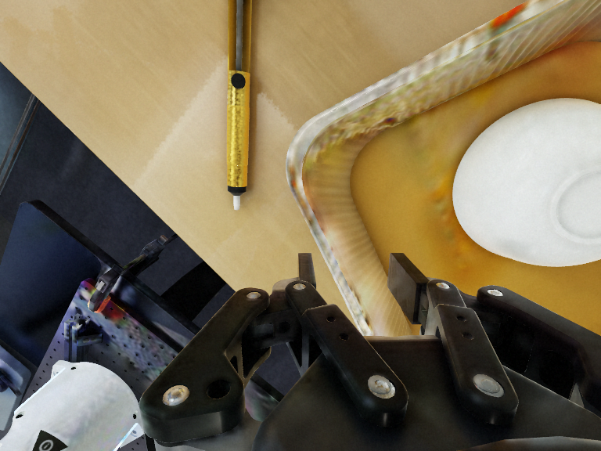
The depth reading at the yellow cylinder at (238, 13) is 23.8 cm.
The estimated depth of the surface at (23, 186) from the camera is 141.1 cm.
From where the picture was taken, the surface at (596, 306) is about 25.2 cm away.
